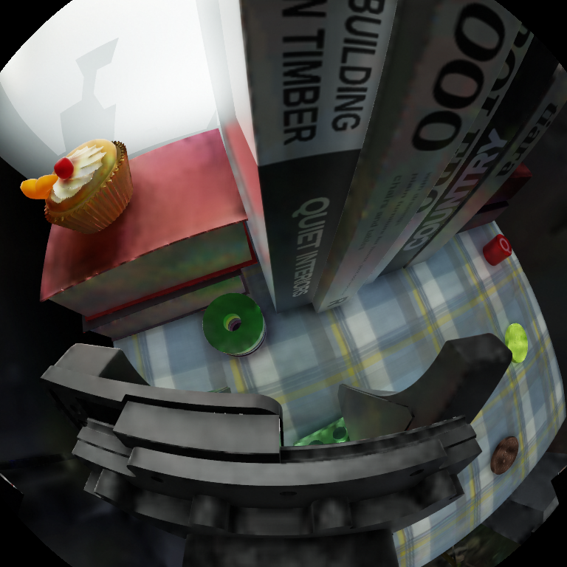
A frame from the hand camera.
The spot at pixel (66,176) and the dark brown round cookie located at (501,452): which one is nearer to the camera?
spot at pixel (66,176)
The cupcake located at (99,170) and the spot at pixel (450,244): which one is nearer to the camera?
cupcake located at (99,170)
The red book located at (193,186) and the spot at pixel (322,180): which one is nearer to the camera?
spot at pixel (322,180)
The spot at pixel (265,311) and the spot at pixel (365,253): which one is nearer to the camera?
spot at pixel (365,253)
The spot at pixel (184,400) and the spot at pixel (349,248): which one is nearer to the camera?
spot at pixel (184,400)
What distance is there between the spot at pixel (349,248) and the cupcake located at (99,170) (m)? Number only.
0.135
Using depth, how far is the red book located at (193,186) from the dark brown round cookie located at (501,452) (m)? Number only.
0.371
